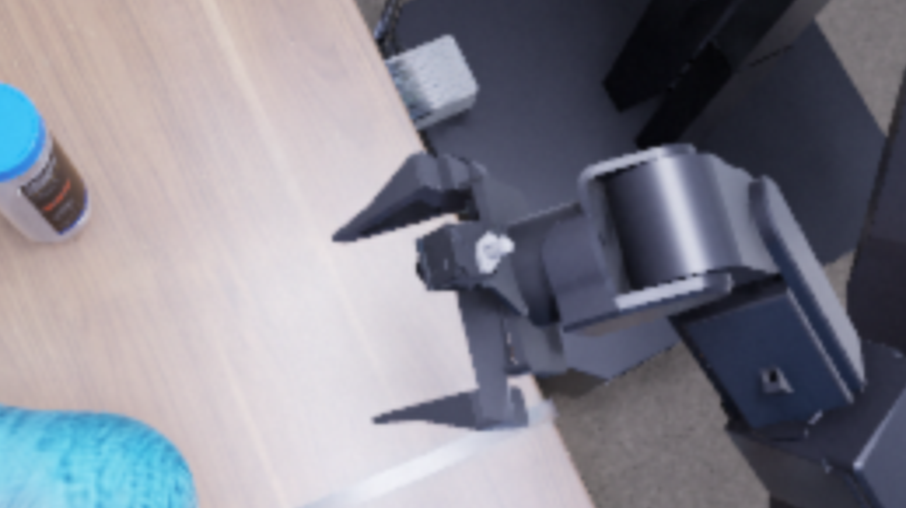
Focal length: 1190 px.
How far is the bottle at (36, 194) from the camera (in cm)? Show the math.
True size ≈ 6.1 cm
Edge pixels: (3, 216), (76, 168)
Size in the image = √((76 - 3)² + (216 - 168)²) = 87 px
Distance = focal length · true size / size in the image = 1190 · 6.1 / 87 = 83.4 cm
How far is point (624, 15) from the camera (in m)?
1.720
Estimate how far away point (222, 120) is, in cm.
97.2
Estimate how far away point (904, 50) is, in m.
2.049
